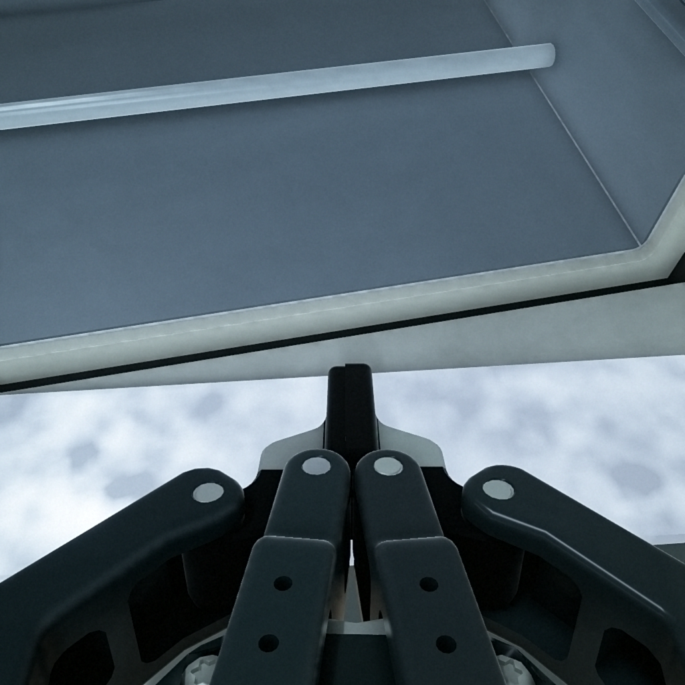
- I'm trying to aim at the surface at column 150, row 333 — tell me the sideways and up/down shift. Report lengths in m. Roughly is fine.
- left 0.06 m, then up 0.00 m
- Could you tell me how far to the left or right the surface at column 130, row 142 is from the fingers (m)? Roughly is fine.
- left 0.08 m
- What's the image-vertical offset of the surface at column 130, row 142 from the gripper's line in the wrist camera (m)? Roughly is fine.
- up 0.04 m
- Would a 0.02 m advance of the TCP along its approach vector fall short of the surface at column 150, row 333?
- yes
- Gripper needs to go left or right to reach the surface at column 55, row 177?
- left
- Along the gripper's pointing direction, how far is the fingertip plane from the surface at column 130, row 142 (m)? Roughly is fine.
- roughly 0.11 m
- Please tell me if, in the camera image, the end effector must shift up or down to be aimed at the surface at column 55, row 177.
- up
